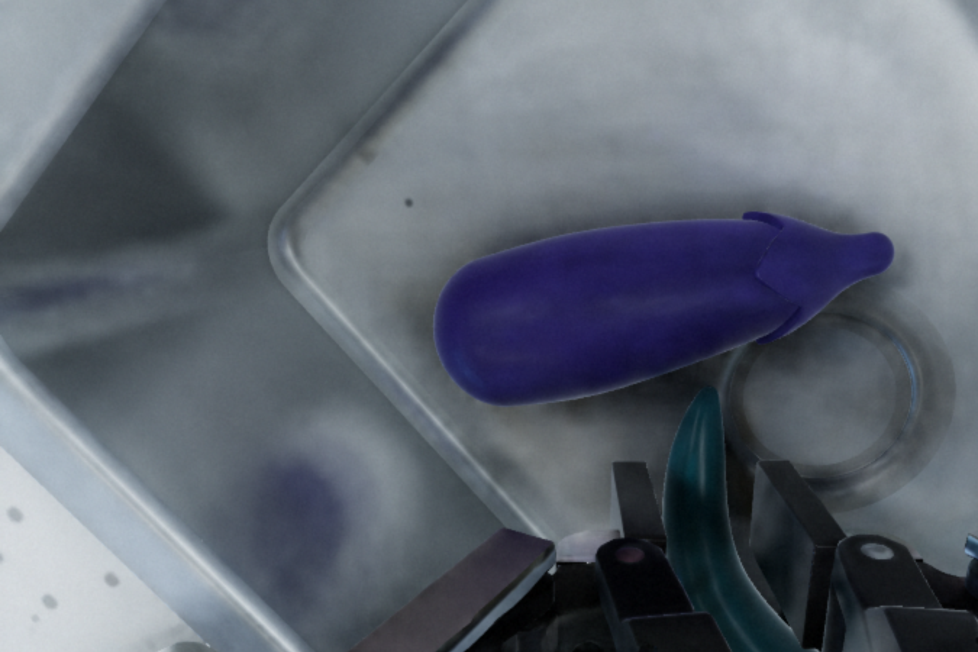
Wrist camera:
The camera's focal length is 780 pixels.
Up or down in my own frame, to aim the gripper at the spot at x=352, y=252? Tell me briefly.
It's up.
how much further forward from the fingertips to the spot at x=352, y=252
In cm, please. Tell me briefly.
That'd be 2.4 centimeters.
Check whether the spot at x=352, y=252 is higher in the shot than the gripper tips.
Yes.
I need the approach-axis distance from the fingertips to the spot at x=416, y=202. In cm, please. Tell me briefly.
2.2 centimeters from the fingertips.
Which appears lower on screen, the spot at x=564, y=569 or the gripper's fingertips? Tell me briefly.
In the photo, the spot at x=564, y=569 appears lower than the gripper's fingertips.
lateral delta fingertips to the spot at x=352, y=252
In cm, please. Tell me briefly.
About 7.5 centimeters to the left.
